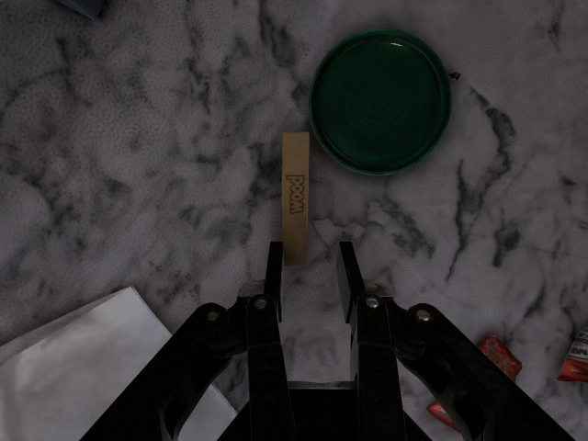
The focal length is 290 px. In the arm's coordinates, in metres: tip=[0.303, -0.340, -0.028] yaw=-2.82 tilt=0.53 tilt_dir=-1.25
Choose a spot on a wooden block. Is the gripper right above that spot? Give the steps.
Wooden block: pixel (296, 219)
Where the gripper would land: (307, 246)
Error right in the image ≈ -0.008 m
Error up in the image ≈ 0.020 m
Image right, in the arm's axes = (cos(yaw), sin(yaw)) = (cos(-2.82), sin(-2.82)) = (-0.949, -0.316)
Image up, in the arm's axes = (-sin(yaw), cos(yaw)) = (0.316, -0.949)
Move = error right · image right + error up · image up = -0.008 · (-0.949, -0.316) + 0.020 · (0.316, -0.949) = (0.014, -0.016) m
New position = tip + move = (0.303, -0.340) + (0.014, -0.016) = (0.317, -0.356) m
Distance to move = √(0.014² + (-0.016)²) = 0.021 m
Lined up (within 0.02 m)? 0.021 ≥ 0.02, so no
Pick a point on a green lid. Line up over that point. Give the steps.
Green lid: pixel (392, 88)
Where the gripper would land: (307, 246)
Error right in the image ≈ 0.051 m
Error up in the image ≈ 0.098 m
Image right, in the arm's axes = (cos(yaw), sin(yaw)) = (cos(-2.82), sin(-2.82)) = (-0.949, -0.316)
Image up, in the arm's axes = (-sin(yaw), cos(yaw)) = (0.316, -0.949)
Move = error right · image right + error up · image up = 0.051 · (-0.949, -0.316) + 0.098 · (0.316, -0.949) = (-0.017, -0.109) m
New position = tip + move = (0.303, -0.340) + (-0.017, -0.109) = (0.286, -0.449) m
Distance to move = √((-0.017)² + (-0.109)²) = 0.110 m
Lined up to begin with (within 0.02 m)? 0.110 ≥ 0.02, so no
